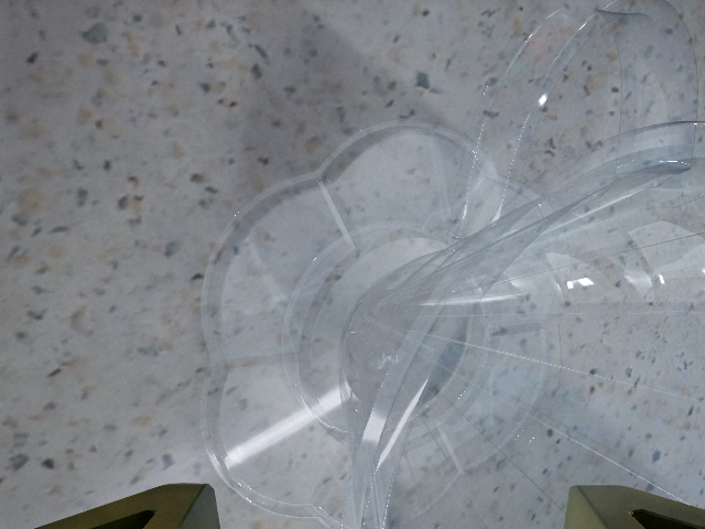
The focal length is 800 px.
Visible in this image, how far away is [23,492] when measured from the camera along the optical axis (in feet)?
0.52

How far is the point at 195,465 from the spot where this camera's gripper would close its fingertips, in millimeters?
90

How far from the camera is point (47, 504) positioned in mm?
161

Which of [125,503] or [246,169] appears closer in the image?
[125,503]

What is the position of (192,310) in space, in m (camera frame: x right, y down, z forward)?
(-0.033, 0.010, 0.167)

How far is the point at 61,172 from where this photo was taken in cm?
15.0

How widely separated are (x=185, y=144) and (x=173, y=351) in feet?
0.14

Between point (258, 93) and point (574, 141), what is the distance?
0.287ft

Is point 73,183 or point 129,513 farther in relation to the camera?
point 73,183

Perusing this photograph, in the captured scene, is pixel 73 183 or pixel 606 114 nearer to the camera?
pixel 73 183

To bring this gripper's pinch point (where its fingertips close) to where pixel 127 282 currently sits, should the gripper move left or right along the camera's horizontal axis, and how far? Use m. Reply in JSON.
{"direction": "left", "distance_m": 0.048}

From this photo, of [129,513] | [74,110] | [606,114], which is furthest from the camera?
[606,114]

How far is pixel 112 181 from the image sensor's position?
154 millimetres

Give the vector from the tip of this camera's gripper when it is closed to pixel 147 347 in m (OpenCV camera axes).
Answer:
(-0.046, -0.013, 0.070)

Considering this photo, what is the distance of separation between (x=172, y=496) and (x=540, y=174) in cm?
14.5

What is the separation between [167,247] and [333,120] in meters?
0.04

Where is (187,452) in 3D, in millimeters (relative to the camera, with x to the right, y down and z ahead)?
(-36, 41, 174)

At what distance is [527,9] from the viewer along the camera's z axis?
0.19m

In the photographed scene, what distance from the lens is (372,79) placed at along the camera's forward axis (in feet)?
0.58

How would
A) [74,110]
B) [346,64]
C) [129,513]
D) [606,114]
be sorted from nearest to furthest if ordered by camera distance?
[129,513]
[74,110]
[346,64]
[606,114]

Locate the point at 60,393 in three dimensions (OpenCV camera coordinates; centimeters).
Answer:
(-5.8, 2.5, 15.8)

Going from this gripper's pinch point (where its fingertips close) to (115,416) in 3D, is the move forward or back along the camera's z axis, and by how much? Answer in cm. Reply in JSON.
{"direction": "forward", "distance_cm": 6.9}

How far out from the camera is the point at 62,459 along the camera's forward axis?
16.1 cm

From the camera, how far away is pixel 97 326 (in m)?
0.16

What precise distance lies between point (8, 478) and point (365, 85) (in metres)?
0.11

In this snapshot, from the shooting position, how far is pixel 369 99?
177mm
